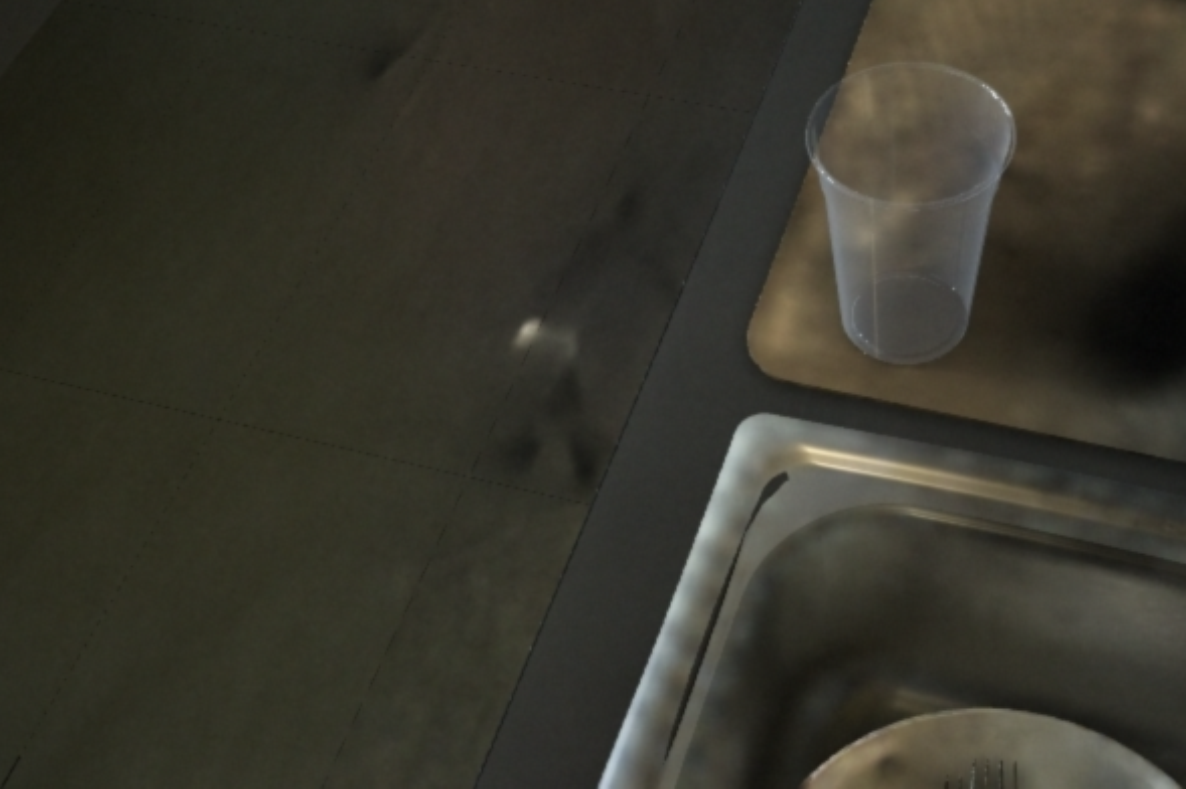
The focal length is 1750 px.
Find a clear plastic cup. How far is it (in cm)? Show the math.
Location: (903, 182)
Edges: (855, 344), (931, 62)
Span in the image = √((931 - 855)² + (344 - 62)²) = 292 px
True span ≈ 13.2 cm
Depth = focal length · true span / span in the image = 1750 · 13.2 / 292 = 79.1 cm
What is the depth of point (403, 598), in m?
1.76
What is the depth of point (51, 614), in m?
1.78
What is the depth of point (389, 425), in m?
1.90
